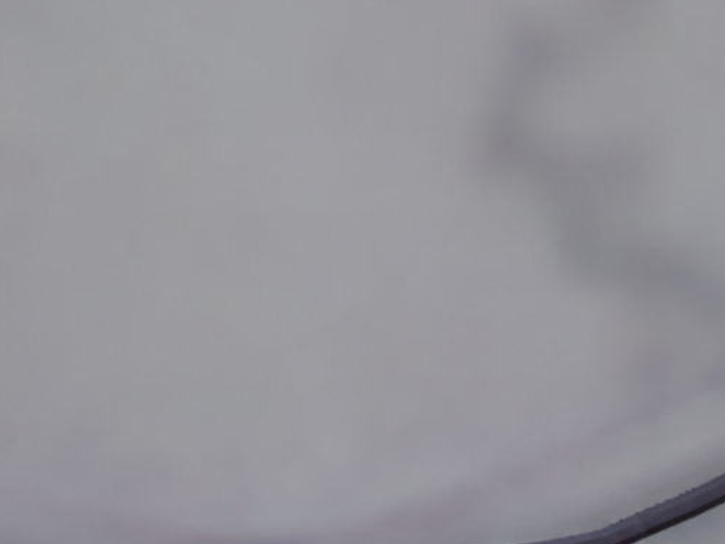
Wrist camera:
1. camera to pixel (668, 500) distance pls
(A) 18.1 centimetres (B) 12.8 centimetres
(B)
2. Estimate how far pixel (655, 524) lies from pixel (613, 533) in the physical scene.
0.5 centimetres.
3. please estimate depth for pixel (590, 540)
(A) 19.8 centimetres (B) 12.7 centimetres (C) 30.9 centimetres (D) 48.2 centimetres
(B)
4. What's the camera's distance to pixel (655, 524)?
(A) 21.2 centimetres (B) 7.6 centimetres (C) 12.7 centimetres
(C)
